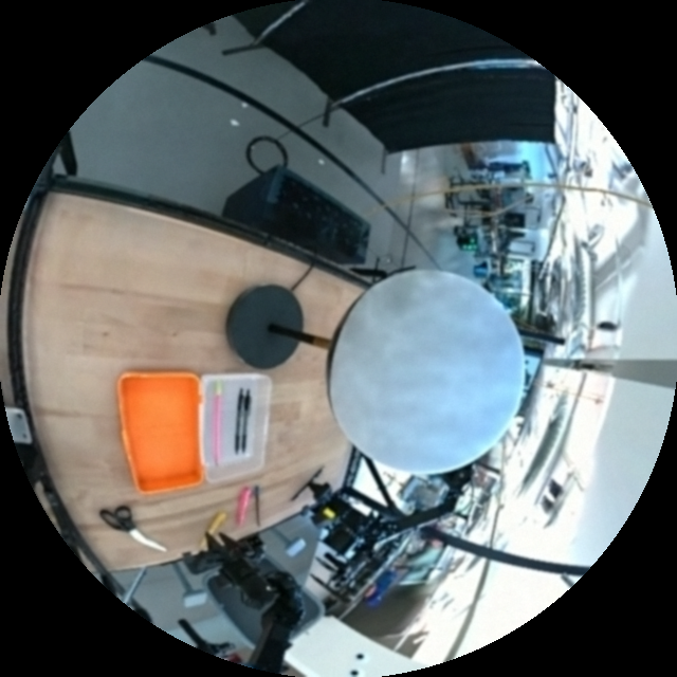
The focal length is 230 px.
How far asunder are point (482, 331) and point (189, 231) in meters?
0.38

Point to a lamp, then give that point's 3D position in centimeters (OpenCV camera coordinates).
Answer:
(405,384), at (4.0, 2.7, 13.4)

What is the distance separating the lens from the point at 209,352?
1.128 feet

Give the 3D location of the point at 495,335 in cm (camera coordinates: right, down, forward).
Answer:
(10.3, -0.2, 13.0)

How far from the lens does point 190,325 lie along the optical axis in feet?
1.02

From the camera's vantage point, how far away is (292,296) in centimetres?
41.8

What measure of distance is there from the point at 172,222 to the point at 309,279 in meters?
0.29

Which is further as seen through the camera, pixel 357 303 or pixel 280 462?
pixel 280 462

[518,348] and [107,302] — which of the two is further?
[107,302]

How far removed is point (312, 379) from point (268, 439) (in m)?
0.17

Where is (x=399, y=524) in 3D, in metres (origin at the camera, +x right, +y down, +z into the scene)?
(0.148, 0.452, 0.434)

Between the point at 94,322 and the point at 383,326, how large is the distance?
0.36 m

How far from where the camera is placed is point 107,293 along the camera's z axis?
20.0 centimetres

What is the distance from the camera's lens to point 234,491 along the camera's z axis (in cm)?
41.2

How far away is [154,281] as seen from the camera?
0.25 metres

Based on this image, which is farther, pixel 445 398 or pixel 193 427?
pixel 193 427

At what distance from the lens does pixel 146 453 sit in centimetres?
26.2

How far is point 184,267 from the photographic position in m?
0.28
